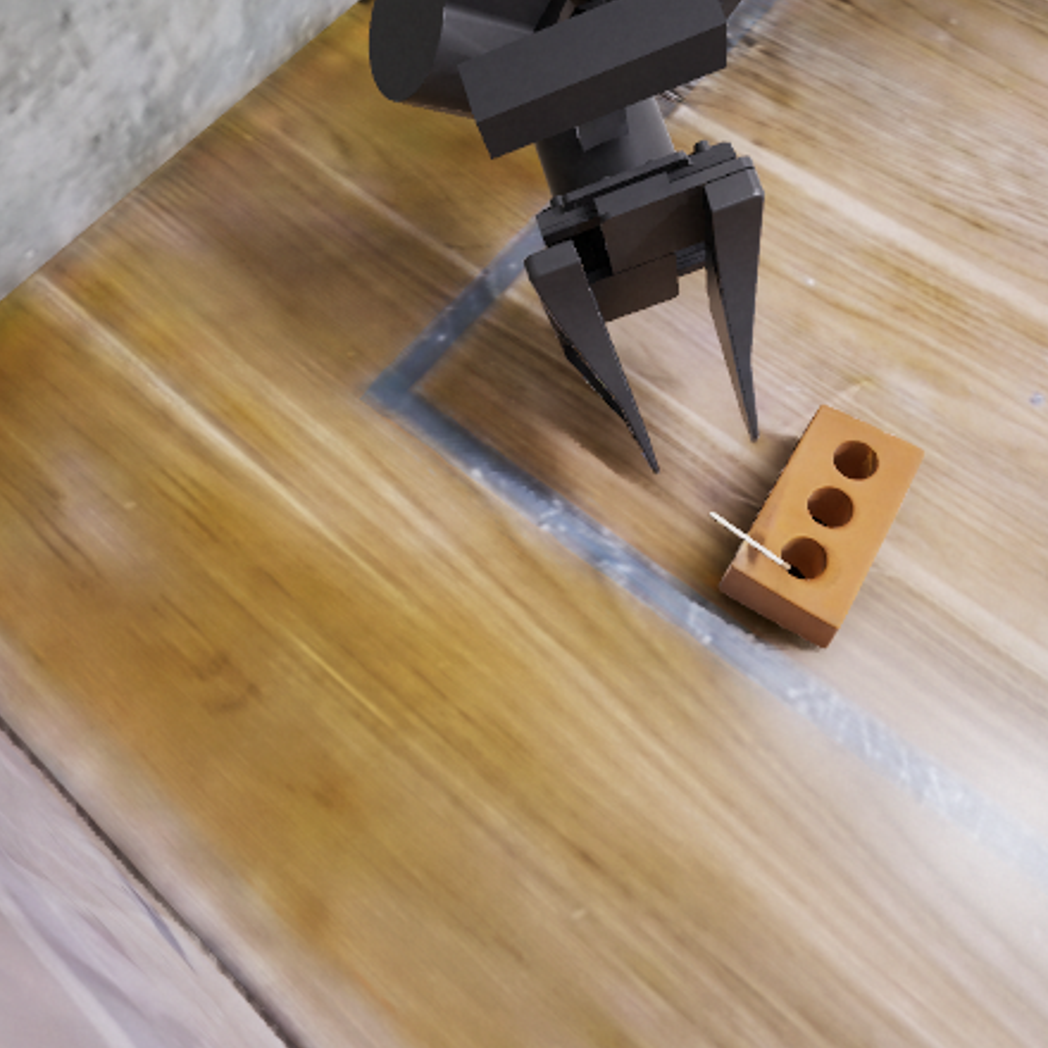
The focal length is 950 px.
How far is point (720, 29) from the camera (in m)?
0.320
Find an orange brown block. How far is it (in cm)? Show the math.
Pixel: (839, 460)
Endpoints: (771, 621), (870, 424)
Apparent size = sqrt((870 - 771)^2 + (621 - 424)^2) = 220 px
Actual size ≈ 10.6 cm
Distance from the camera = focal length * actual size / apparent size = 950 * 10.6 / 220 = 45.8 cm
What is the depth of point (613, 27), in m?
0.327
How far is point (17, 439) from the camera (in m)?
0.530
